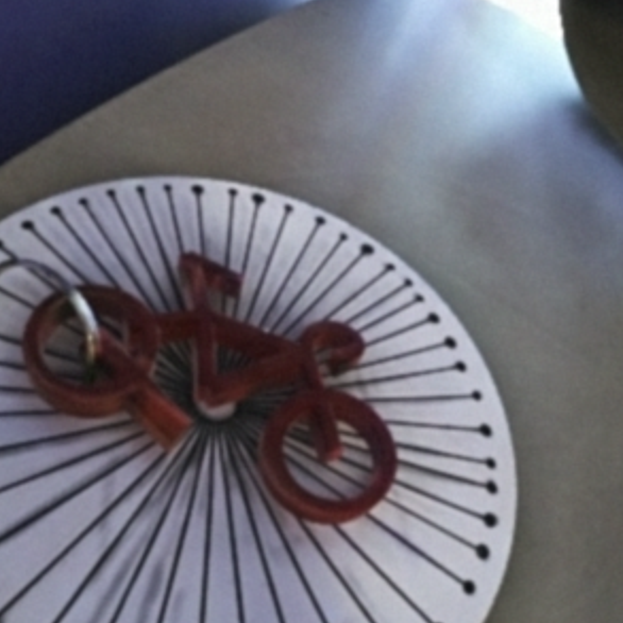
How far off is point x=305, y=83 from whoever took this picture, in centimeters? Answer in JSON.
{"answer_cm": 16.8}

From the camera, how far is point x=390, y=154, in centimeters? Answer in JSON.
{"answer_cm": 15.5}

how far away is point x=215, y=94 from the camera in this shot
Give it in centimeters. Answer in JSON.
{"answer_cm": 14.9}

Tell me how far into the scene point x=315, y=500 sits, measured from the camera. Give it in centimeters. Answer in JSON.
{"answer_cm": 7.3}

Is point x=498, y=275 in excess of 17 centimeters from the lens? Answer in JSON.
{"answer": false}

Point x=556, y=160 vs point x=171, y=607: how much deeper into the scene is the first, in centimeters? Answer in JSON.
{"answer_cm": 13.0}

